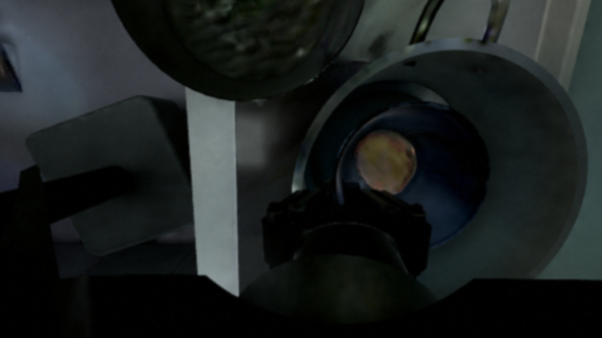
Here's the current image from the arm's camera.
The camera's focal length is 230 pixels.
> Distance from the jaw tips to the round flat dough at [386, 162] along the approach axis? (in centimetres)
6.7 cm
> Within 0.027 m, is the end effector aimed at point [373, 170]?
nope
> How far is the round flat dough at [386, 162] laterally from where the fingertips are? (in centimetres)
right by 6.7 cm
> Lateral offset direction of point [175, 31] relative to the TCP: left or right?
left
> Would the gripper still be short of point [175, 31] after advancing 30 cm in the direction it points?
nope
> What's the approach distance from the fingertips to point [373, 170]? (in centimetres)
6.7 cm
